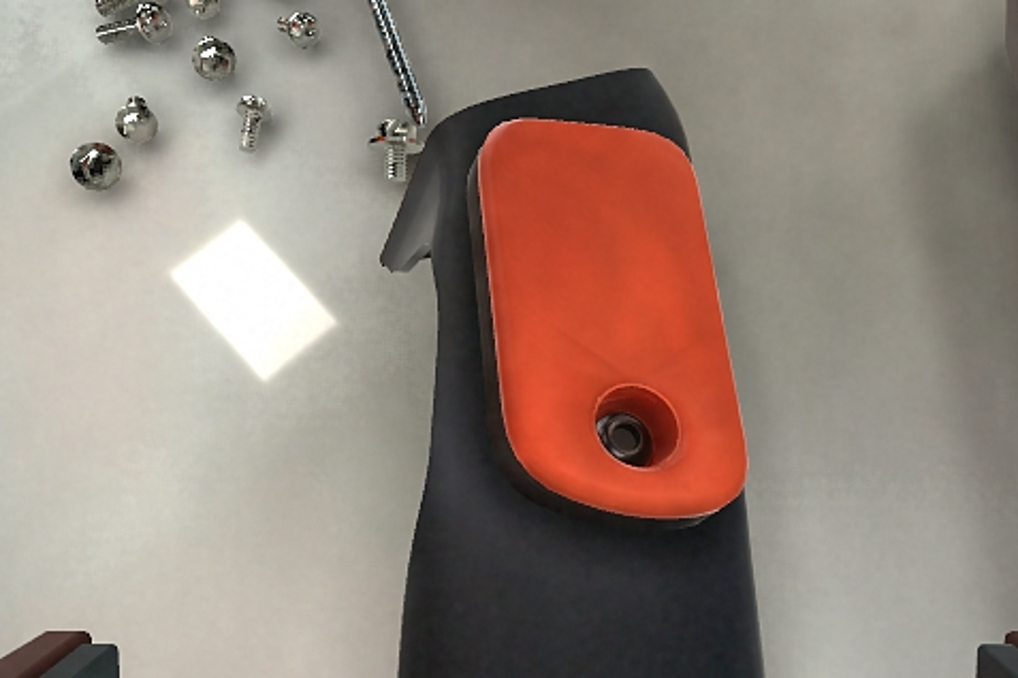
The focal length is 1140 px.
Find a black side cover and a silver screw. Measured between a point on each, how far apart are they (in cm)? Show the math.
Black side cover: pixel (600, 634), depth ~ 17.1 cm
Silver screw: pixel (107, 167), depth ~ 31.8 cm
Difference in the image plane ~ 16.4 cm
Depth difference = 31.8 - 17.1 = 14.7 cm
Total distance = sqrt(difference in the image plane**2 + depth difference**2) = sqrt(16.4**2 + 14.7**2) = 22.0 cm
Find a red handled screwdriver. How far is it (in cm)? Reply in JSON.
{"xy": [393, 37], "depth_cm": 31.4}
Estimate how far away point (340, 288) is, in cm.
29.2
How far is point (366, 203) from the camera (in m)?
0.30
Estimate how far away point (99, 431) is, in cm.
28.3
